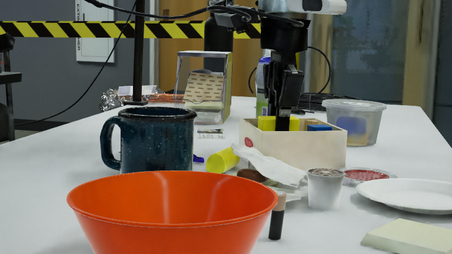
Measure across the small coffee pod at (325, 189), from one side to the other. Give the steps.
Physical size ≈ 3.8 cm
Opposite edges: (308, 188), (341, 190)
Size in pixels = sqrt((341 - 308)^2 + (190 - 188)^2) = 33 px
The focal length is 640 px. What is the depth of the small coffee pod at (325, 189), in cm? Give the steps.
Distance from the camera = focal length * physical size / size in pixels = 640 * 3.8 / 33 = 73.7 cm
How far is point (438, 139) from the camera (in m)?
1.264
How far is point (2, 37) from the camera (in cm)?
133.6
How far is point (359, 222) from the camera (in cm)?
69.8
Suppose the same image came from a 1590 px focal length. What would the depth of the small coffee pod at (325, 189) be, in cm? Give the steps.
Distance from the camera = focal length * physical size / size in pixels = 1590 * 3.8 / 33 = 183.1 cm
